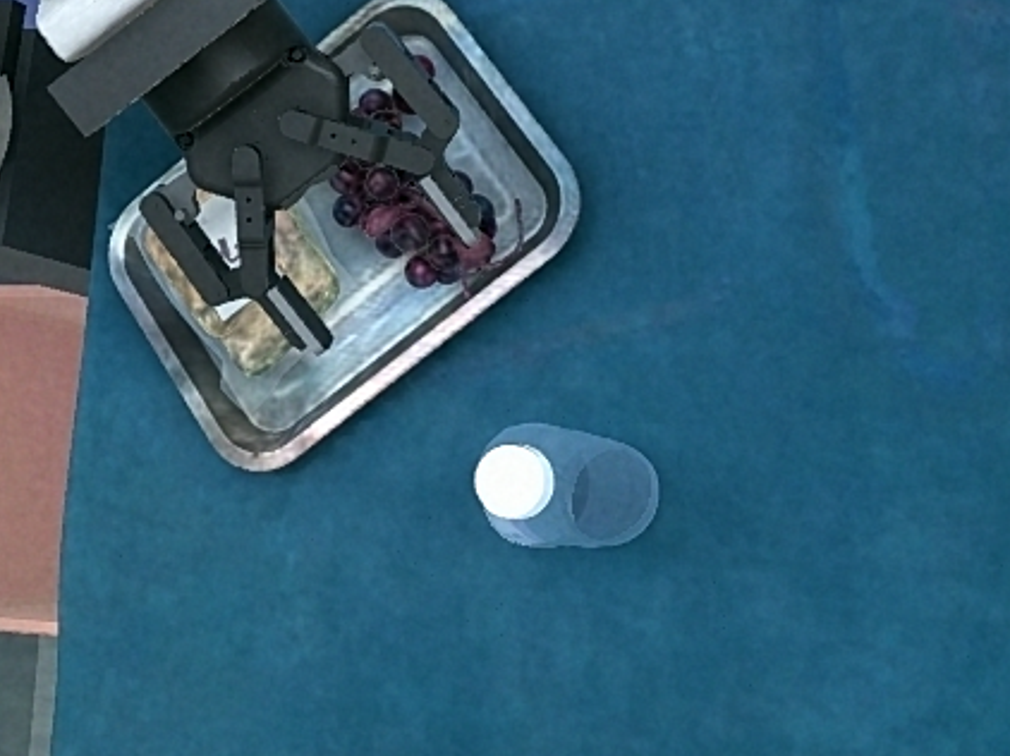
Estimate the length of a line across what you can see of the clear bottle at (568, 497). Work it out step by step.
Real size ~ 5.4 cm
Endpoints: (567, 545), (571, 430)
Size in pixels = sqrt((571 - 567)**2 + (545 - 430)**2) = 115 px
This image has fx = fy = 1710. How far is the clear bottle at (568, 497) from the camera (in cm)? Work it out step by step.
Distance = focal length * real size / size in pixels = 1710 * 5.4 / 115 = 80.3 cm
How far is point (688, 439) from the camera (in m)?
0.89
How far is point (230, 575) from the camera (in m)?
0.97
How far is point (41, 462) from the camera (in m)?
1.64
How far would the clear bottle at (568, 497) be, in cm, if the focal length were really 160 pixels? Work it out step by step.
Distance = focal length * real size / size in pixels = 160 * 5.4 / 115 = 7.5 cm
